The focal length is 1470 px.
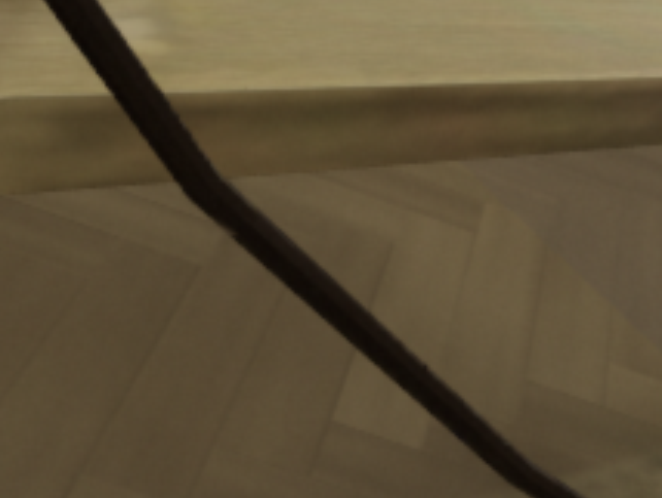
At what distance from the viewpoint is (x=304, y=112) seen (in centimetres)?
42.9

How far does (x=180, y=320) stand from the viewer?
1.496m

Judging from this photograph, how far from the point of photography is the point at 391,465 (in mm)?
1388

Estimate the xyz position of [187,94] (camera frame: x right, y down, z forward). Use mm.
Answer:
(-38, -41, 402)

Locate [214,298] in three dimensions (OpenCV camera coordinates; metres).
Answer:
(-0.119, 0.052, 1.544)

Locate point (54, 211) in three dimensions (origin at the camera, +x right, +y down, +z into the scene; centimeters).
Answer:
(-29.0, -3.8, 159.9)

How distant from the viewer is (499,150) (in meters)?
0.488

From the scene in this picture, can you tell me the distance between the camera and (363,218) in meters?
1.771

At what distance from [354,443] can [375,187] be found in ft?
1.695

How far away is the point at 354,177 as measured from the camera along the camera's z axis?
1.849m

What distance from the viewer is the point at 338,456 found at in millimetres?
1379

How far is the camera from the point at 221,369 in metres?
1.445

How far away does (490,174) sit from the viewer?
1.963 meters
